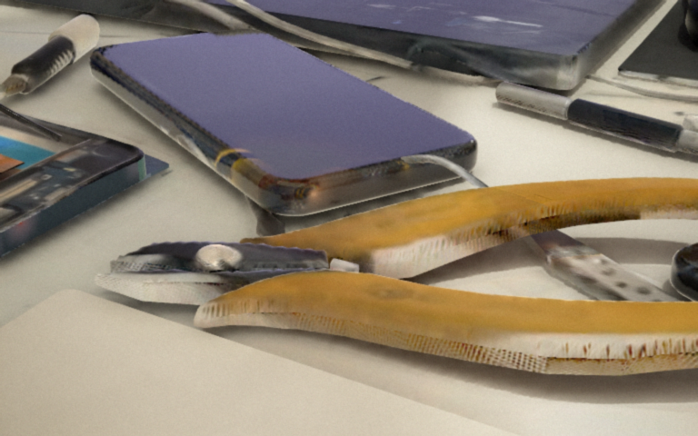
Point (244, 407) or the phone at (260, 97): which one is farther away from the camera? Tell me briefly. Looks like the phone at (260, 97).
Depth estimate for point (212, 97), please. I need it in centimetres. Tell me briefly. 32.6 centimeters, roughly.
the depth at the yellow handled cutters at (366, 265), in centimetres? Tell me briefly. Estimated at 24.4 centimeters.
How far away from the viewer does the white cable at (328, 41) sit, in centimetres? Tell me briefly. It's 40.1 centimeters away.
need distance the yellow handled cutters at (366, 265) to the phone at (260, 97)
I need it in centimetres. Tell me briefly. They're about 10.4 centimeters apart.
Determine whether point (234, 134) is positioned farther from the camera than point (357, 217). yes
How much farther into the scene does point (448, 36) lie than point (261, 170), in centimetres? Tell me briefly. About 10.6 centimeters further away.
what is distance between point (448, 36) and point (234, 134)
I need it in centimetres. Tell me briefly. It's about 11.8 centimeters.
